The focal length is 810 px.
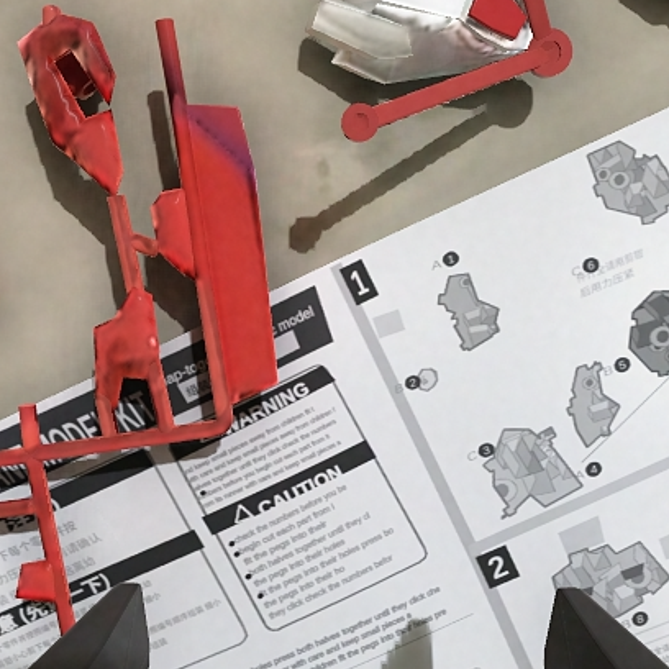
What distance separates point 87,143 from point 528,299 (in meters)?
0.078

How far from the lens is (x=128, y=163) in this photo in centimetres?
14.1

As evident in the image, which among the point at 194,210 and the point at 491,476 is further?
the point at 491,476

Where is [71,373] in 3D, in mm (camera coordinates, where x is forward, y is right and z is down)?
(147, -48, 7)

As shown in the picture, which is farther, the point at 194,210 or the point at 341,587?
the point at 341,587

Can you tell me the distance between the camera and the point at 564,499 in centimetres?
15.0

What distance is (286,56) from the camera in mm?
139

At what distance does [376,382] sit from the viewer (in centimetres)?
14.7

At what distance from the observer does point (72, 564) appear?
0.150 metres

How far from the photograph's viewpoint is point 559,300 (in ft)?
0.472

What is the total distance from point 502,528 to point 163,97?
9.9 centimetres

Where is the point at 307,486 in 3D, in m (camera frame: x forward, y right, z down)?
(0.148, -0.005, 0.028)

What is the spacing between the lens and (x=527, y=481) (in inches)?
5.89

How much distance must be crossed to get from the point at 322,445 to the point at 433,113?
0.061m

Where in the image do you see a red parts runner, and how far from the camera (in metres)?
(207, 205), 0.127 metres

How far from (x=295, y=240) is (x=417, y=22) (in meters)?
0.041

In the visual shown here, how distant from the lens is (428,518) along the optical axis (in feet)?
0.496
